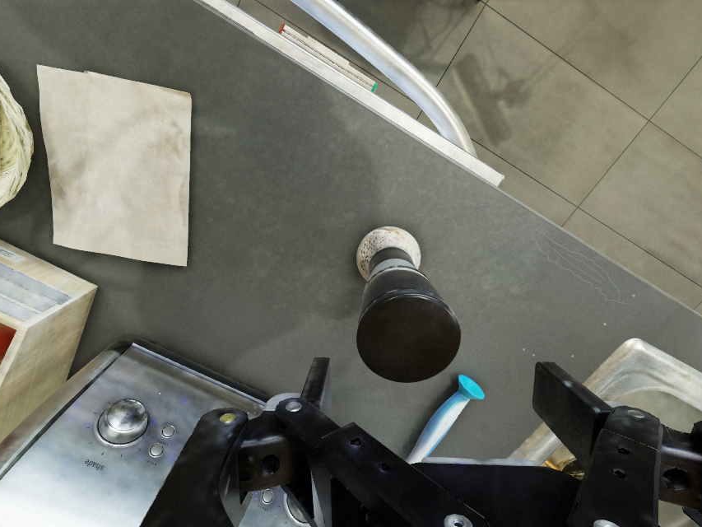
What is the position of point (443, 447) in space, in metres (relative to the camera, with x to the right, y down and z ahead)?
(0.109, 0.219, 0.423)

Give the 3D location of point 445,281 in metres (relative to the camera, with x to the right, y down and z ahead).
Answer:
(0.092, 0.017, 0.349)

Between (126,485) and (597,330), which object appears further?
(597,330)

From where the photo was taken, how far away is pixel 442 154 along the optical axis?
30.8 cm

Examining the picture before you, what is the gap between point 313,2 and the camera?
1.115 ft

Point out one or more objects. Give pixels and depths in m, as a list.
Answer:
- woven basket [16, 130]: 0.257 m

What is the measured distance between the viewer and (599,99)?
105.9cm

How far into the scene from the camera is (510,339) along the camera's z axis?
0.370 metres

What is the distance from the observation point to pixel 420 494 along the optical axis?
0.227 feet

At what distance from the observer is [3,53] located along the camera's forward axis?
28.8 centimetres

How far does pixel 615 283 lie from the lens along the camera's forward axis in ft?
1.133

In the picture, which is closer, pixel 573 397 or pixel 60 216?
pixel 573 397

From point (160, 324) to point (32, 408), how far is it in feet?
0.494

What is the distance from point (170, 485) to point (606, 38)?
1.375m

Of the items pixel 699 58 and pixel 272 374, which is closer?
pixel 272 374

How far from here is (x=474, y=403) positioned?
1.312ft

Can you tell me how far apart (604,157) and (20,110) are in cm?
135.8

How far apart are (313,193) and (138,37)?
184 millimetres
